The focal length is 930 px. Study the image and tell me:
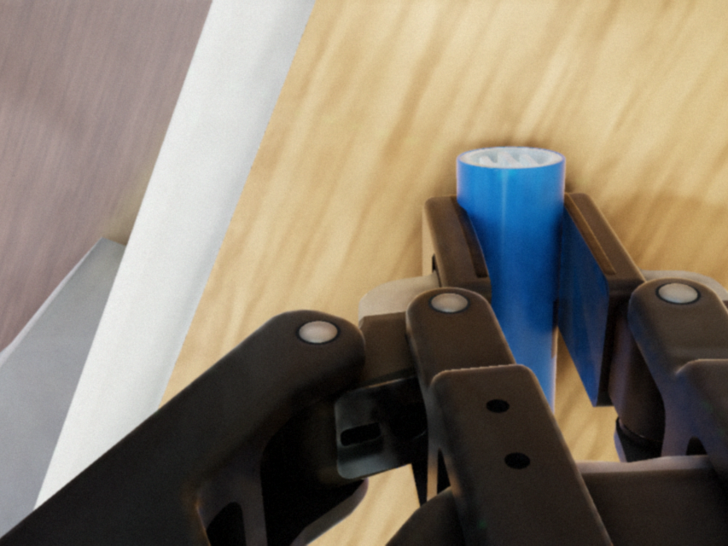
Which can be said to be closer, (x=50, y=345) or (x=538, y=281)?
(x=538, y=281)

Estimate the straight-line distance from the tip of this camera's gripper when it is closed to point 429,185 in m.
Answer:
0.02

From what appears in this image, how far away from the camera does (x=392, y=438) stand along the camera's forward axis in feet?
0.41

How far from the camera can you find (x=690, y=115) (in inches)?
6.68

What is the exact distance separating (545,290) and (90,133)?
80.9 centimetres

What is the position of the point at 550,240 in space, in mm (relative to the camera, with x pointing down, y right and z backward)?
(-6, 31, -156)

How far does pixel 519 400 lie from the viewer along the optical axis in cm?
9.7

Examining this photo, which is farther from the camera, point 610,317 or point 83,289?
point 83,289

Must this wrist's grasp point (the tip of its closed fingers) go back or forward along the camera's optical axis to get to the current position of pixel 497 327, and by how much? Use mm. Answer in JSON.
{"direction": "back", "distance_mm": 52}

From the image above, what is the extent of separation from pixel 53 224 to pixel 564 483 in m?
0.91

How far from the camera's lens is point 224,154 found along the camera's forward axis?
0.583ft

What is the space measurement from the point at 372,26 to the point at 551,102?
3.5 centimetres

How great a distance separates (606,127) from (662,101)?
0.01m

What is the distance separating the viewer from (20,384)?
0.64 meters

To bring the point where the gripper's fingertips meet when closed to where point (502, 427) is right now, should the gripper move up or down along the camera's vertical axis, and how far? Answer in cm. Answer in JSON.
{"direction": "down", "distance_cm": 2.0}

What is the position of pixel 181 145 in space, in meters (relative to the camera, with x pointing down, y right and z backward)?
(-0.024, -0.035, -0.177)

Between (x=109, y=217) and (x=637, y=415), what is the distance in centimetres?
85.2

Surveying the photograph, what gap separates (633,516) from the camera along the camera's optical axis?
0.301 feet

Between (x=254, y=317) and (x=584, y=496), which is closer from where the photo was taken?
(x=584, y=496)

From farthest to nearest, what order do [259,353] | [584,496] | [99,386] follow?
[99,386]
[259,353]
[584,496]

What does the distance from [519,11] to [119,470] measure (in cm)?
10.7

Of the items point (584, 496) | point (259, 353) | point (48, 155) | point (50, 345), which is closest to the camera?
point (584, 496)

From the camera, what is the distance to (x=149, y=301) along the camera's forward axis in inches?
7.37

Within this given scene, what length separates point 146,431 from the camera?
4.02 inches

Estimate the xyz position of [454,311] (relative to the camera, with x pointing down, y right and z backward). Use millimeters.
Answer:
(5, 12, -123)

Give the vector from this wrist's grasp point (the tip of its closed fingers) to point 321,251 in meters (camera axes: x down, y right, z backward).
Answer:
(0.001, -0.033, -0.005)

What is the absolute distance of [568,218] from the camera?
15.6cm
